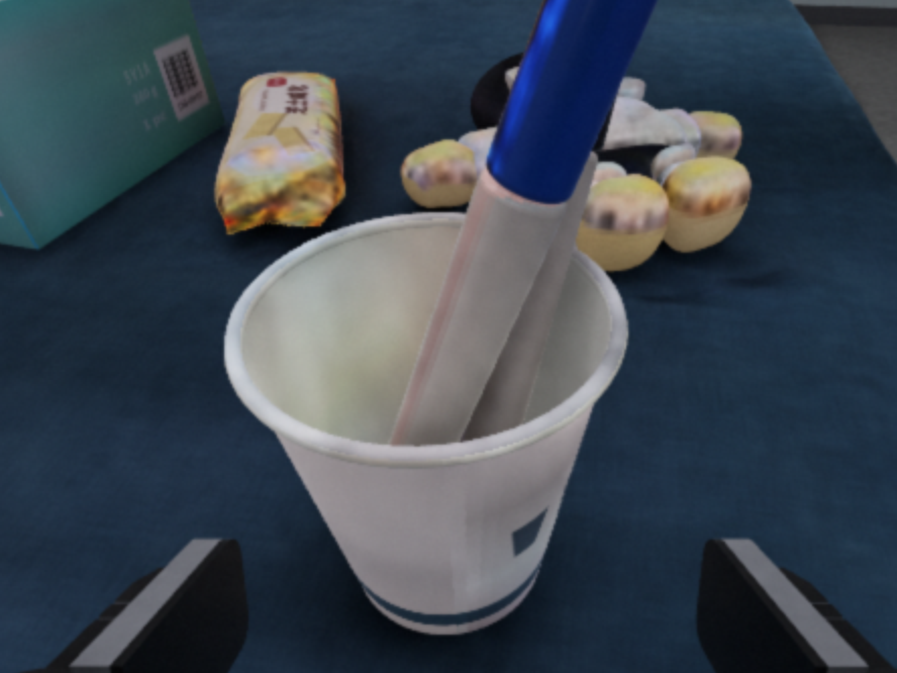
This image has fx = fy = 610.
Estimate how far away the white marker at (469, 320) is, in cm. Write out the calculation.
Real size ≈ 1.5 cm
Edges: (434, 305), (507, 337)
Size in pixels = √((507 − 434)² + (337 − 305)²) = 80 px
Distance = focal length × real size / size in pixels = 610 × 1.5 / 80 = 11.4 cm
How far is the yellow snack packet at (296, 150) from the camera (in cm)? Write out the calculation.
Real size ≈ 5.9 cm
Edges: (222, 155), (341, 147)
Size in pixels = √((341 − 222)² + (155 − 147)²) = 119 px
Distance = focal length × real size / size in pixels = 610 × 5.9 / 119 = 30.2 cm
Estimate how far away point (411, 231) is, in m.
0.142
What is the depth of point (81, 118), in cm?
30.2
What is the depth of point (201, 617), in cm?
9.6
